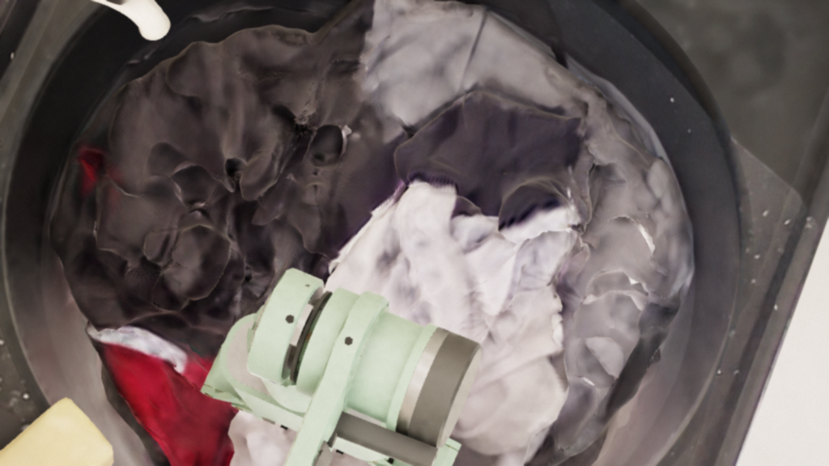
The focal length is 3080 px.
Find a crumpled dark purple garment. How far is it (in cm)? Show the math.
Location: (529, 179)
Edges: (404, 141), (589, 191)
Span in pixels = sqrt((589 - 404)^2 + (191 - 141)^2) = 192 px
Actual span: about 12.5 cm
Depth = focal length * actual span / span in pixels = 3080 * 12.5 / 192 = 200.5 cm
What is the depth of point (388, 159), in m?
2.028
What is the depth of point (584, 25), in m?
2.058
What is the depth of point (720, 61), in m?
2.006
